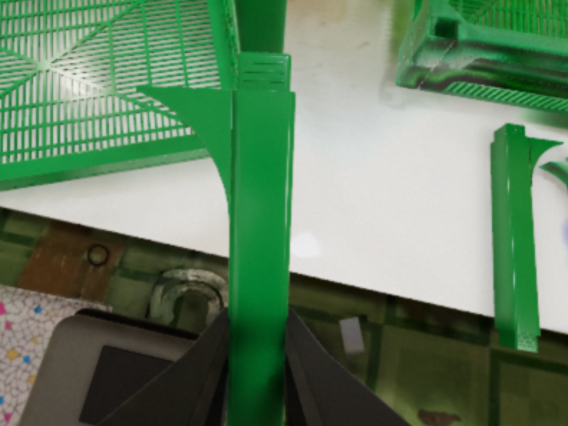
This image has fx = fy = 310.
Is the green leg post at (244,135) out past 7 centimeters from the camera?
yep
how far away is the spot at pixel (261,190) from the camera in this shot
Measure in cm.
The depth is 9.2 centimeters.
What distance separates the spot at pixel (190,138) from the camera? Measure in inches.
Maybe 8.0 inches.
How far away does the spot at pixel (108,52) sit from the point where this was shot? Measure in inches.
Estimated at 10.8 inches.
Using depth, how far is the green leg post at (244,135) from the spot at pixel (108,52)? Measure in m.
0.269 meters
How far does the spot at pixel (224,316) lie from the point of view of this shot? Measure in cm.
Its depth is about 9.9 centimeters.
